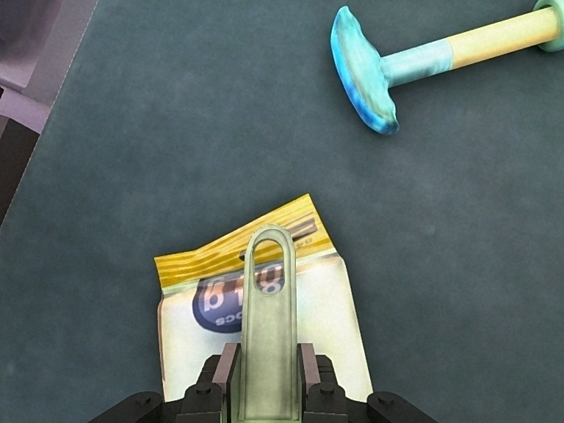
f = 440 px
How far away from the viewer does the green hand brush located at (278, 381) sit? Its depth is about 7.0 inches.
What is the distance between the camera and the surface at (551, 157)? Estimated at 9.6 inches.
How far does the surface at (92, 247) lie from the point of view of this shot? About 9.6 inches from the camera.
